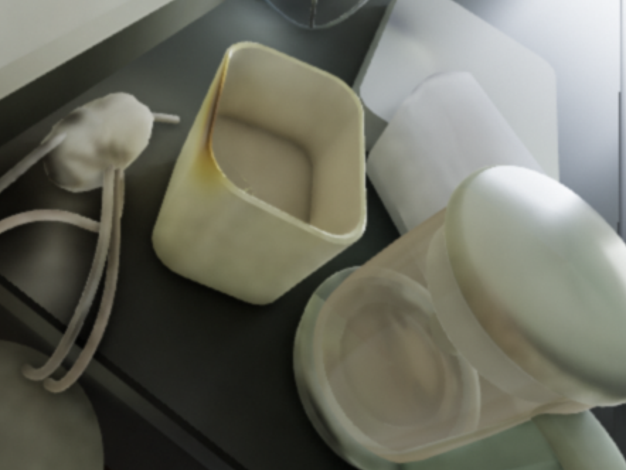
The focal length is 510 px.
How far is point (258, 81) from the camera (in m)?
0.393
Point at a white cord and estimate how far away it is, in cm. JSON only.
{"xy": [122, 133], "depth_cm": 39.5}
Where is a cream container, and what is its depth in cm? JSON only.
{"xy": [293, 121], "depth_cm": 42.0}
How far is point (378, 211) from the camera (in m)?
0.514
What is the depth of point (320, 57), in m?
0.628
